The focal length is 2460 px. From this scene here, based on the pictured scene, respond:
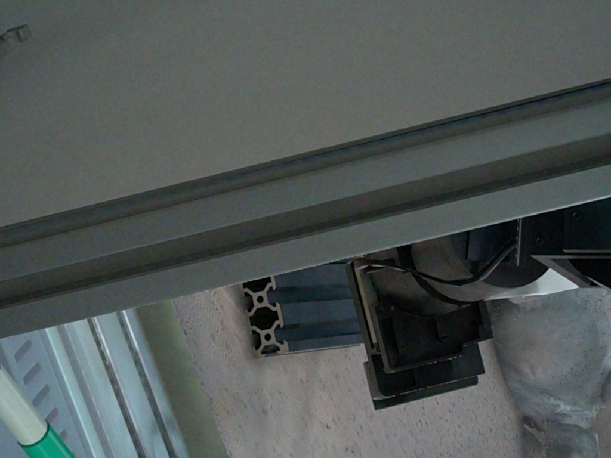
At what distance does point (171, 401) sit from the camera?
1.22 meters

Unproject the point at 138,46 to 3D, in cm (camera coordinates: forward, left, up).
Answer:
(100.8, 6.9, 7.5)

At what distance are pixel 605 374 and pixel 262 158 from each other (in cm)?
94.4

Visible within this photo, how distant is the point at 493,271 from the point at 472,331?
0.372ft

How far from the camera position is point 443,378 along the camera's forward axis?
1.25 m

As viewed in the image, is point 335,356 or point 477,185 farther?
point 335,356

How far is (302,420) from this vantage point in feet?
4.35

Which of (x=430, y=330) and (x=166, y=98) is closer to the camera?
(x=166, y=98)

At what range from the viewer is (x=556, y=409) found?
1.68 meters

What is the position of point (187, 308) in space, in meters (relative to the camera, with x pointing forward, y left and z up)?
(1.216, 0.058, -0.039)

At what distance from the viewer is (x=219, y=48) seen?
37.23 inches

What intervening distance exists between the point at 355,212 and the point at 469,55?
8.0cm

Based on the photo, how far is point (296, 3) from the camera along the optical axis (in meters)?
0.98

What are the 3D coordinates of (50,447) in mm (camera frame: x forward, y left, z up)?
(1016, 105, -90)

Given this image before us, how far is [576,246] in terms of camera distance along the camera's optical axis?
3.588ft

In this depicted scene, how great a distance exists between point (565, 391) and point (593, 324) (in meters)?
0.05

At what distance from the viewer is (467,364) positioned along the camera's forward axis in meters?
1.26

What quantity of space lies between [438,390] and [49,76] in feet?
1.13

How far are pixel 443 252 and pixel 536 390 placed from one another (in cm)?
54.4

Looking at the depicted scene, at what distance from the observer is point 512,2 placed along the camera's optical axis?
0.85 metres

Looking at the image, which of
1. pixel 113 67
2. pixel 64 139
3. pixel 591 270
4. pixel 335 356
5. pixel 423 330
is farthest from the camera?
pixel 335 356

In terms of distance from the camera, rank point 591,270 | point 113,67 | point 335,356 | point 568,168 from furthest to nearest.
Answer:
point 335,356, point 591,270, point 113,67, point 568,168
